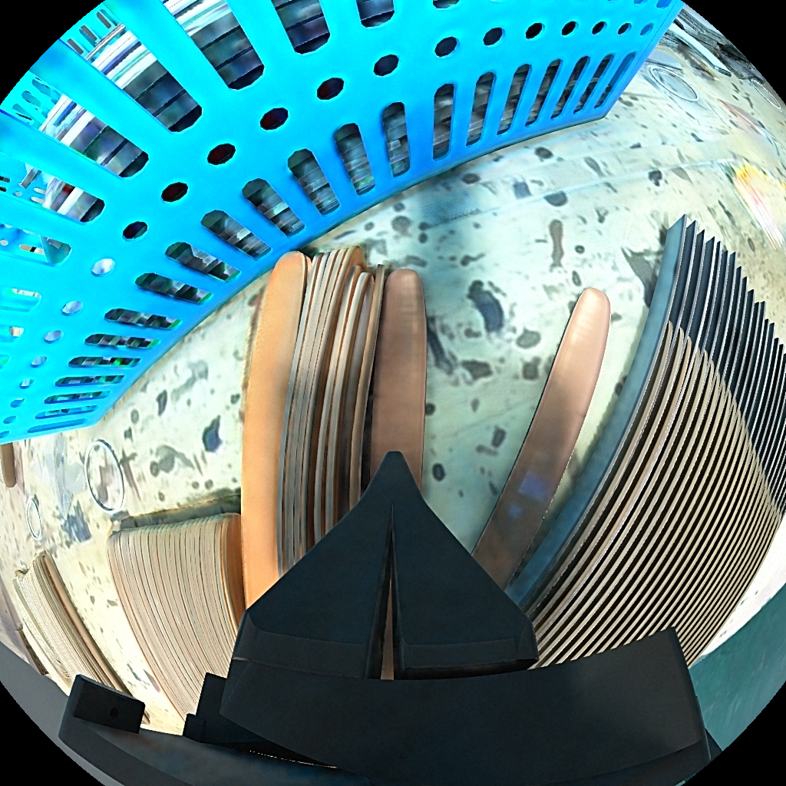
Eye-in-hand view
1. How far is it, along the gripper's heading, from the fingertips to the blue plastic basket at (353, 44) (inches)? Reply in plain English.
The forward offset of the blue plastic basket at (353, 44) from the gripper's fingertips along the gripper's axis is 0.3 in.
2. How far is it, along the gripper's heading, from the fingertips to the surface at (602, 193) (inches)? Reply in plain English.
The forward offset of the surface at (602, 193) from the gripper's fingertips along the gripper's axis is 3.4 in.
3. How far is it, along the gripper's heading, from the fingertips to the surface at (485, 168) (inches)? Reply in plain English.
The forward offset of the surface at (485, 168) from the gripper's fingertips along the gripper's axis is 3.9 in.
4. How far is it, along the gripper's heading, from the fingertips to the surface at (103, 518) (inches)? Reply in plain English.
The forward offset of the surface at (103, 518) from the gripper's fingertips along the gripper's axis is 0.2 in.
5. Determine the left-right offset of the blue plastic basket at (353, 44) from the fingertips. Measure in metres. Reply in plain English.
The TCP must translate sideways to align with the blue plastic basket at (353, 44), by 0.010 m left.
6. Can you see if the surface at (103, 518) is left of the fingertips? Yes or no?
yes
